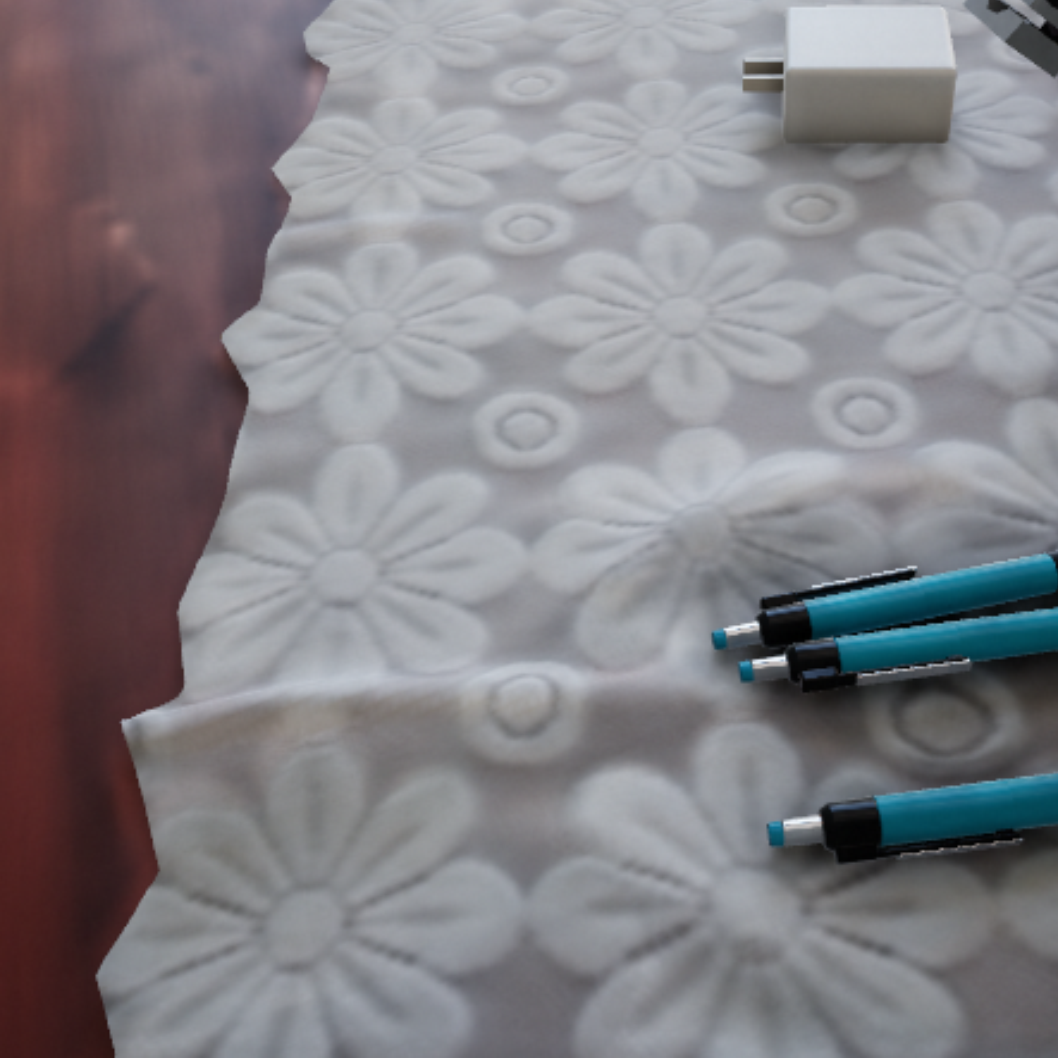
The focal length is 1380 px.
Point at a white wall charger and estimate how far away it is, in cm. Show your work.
Position in the image: (829, 63)
Opposite edges: (783, 75), (957, 75)
Size in pixels = 957 - 783 = 174 px
Actual size ≈ 6.0 cm
Distance from the camera = focal length × actual size / size in pixels = 1380 × 6.0 / 174 = 47.6 cm
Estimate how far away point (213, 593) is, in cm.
35.4
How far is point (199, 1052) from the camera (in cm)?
27.0
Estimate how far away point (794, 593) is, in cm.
33.7
